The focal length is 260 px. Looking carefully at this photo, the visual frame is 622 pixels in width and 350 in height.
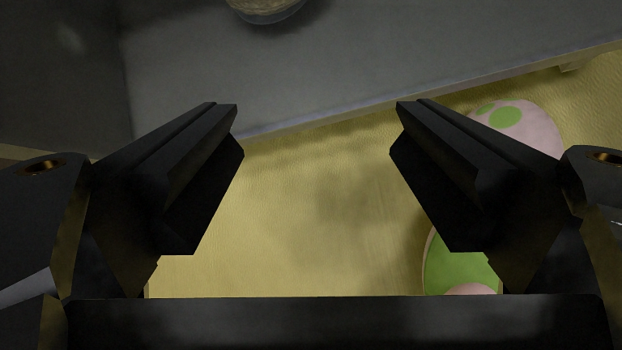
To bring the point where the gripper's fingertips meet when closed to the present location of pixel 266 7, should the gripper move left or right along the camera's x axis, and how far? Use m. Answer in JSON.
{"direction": "left", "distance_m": 0.023}

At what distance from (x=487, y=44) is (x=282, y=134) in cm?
12.2

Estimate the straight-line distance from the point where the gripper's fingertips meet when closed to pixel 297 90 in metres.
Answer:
0.051

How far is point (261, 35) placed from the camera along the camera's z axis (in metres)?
0.154

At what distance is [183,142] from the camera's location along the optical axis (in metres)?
0.063

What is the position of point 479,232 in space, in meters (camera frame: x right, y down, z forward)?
(0.037, 0.013, 0.056)

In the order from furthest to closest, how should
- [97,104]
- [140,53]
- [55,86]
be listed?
1. [140,53]
2. [97,104]
3. [55,86]

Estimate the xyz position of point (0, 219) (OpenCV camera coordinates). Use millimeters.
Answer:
(-34, 5, 29)

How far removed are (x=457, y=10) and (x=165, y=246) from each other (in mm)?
175

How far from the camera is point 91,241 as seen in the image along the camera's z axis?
1.63 inches

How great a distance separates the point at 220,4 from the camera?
0.524 ft

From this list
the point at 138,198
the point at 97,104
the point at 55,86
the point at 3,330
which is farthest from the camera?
the point at 97,104

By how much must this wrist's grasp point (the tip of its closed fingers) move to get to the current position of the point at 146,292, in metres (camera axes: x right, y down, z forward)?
(-0.038, 0.046, -0.050)

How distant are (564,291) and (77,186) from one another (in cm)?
8.1

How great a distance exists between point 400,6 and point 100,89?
0.174 metres

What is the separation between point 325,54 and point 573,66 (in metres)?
0.260

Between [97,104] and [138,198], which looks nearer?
[138,198]

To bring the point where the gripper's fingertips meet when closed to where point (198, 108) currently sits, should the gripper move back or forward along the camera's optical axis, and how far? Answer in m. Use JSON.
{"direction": "back", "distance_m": 0.018}

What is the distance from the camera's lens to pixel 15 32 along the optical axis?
108 millimetres

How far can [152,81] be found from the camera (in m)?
0.160

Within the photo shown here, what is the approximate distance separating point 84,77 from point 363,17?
0.505 feet

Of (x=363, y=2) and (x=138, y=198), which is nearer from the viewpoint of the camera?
(x=138, y=198)

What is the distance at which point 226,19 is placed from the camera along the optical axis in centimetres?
15.8

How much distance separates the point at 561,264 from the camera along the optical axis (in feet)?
0.141

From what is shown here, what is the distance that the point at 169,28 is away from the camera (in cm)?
16.3

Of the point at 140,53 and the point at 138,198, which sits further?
the point at 140,53

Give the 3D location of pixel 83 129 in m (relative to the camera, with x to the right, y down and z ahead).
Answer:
(-0.113, -0.023, 0.128)
